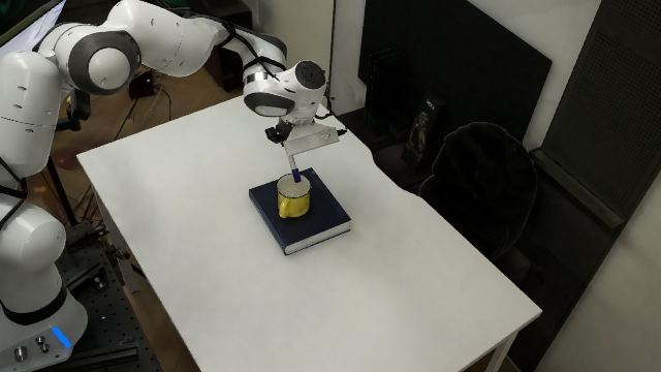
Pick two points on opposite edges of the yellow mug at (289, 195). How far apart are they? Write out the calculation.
Physical size ~ 8.7 cm
Edges: (277, 196), (309, 194)
Size in pixels = sqrt((309 - 277)**2 + (196 - 194)**2) = 32 px
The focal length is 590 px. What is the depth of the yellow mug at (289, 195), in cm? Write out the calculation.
Depth = focal length * physical size / size in pixels = 590 * 8.7 / 32 = 160.4 cm
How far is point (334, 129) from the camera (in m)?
1.407
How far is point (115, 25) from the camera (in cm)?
101.3
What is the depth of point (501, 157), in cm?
161.9
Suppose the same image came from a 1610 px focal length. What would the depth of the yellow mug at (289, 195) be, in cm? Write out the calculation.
Depth = focal length * physical size / size in pixels = 1610 * 8.7 / 32 = 437.7 cm
